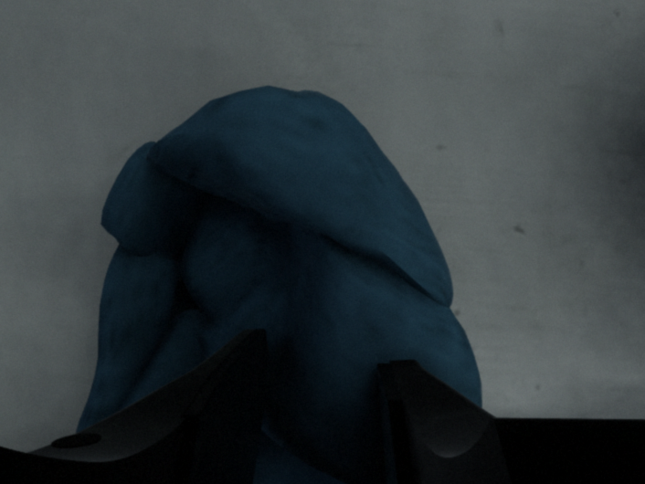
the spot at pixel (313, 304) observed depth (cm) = 13.2
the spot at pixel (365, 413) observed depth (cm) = 11.3
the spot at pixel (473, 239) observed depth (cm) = 22.5
